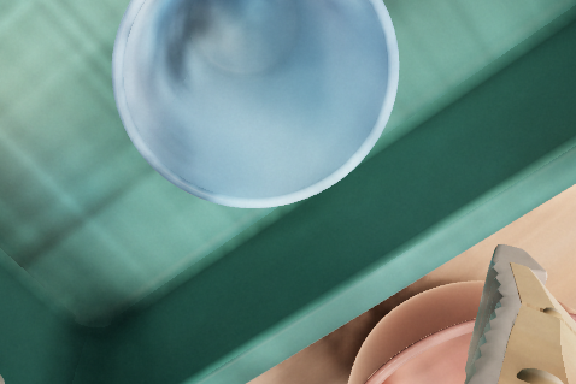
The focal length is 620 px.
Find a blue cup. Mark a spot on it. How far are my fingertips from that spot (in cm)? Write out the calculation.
Where the fingertips would meet: pixel (228, 249), depth ≈ 16.8 cm
Blue cup: pixel (209, 100), depth ≈ 22.8 cm
Forward = object depth - fingertip depth = 22.8 - 16.8 = 6.0 cm
Right of the fingertips ≈ -0.7 cm
Down from the fingertips ≈ -4.5 cm
Distance = √(forward² + right² + down²) = √(6.0² + (-0.7)² + (-4.5)²) = 7.5 cm
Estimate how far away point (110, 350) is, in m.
0.279
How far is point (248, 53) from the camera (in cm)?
24.8
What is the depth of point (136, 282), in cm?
29.3
